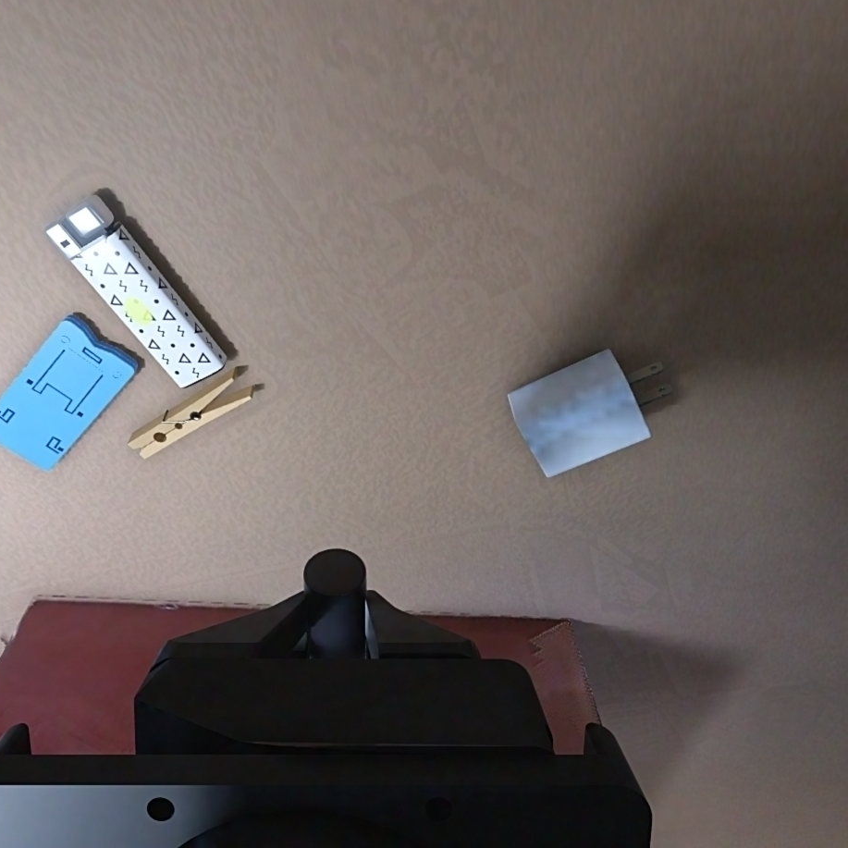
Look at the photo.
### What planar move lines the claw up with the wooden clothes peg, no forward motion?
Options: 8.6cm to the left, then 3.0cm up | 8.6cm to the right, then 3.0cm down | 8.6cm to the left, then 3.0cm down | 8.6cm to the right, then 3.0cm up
8.6cm to the left, then 3.0cm up

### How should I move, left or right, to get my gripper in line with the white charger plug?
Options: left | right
right

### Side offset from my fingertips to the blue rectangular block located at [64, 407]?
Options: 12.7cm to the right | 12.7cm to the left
12.7cm to the left

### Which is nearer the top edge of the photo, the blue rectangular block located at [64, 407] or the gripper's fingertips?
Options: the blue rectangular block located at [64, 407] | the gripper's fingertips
the blue rectangular block located at [64, 407]

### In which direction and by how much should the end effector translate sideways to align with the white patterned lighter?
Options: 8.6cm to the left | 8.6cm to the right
8.6cm to the left

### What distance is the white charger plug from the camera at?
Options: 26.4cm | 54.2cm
26.4cm

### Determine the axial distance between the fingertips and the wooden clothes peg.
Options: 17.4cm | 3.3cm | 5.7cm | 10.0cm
10.0cm

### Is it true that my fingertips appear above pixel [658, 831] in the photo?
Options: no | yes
yes

